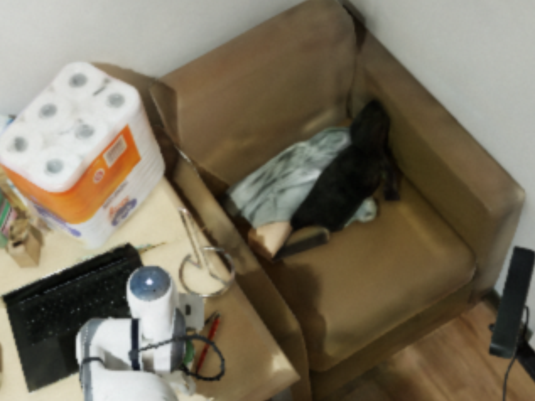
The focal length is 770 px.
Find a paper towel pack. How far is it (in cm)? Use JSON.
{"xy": [98, 133], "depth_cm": 171.8}
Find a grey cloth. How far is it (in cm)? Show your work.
Pixel: (252, 197)
Edge pixels: (234, 220), (350, 143)
Apparent size = sqrt((350 - 234)^2 + (220 - 143)^2) = 139 px
True size ≈ 39.8 cm
Distance from the camera = focal length * true size / apparent size = 770 * 39.8 / 139 = 220.5 cm
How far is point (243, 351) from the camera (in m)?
1.734
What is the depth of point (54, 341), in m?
1.792
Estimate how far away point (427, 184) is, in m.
2.156
